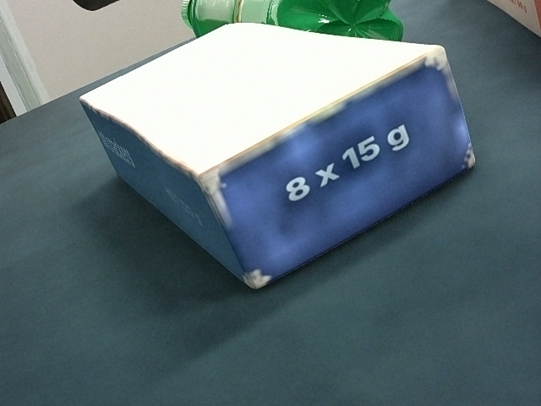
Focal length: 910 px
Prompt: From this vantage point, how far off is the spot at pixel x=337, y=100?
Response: 30.3 cm

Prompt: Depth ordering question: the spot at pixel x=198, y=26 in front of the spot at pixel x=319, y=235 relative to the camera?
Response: no

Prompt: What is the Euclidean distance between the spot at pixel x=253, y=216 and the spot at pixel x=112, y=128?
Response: 13.9 cm

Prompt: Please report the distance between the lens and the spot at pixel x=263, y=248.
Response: 30.0 cm

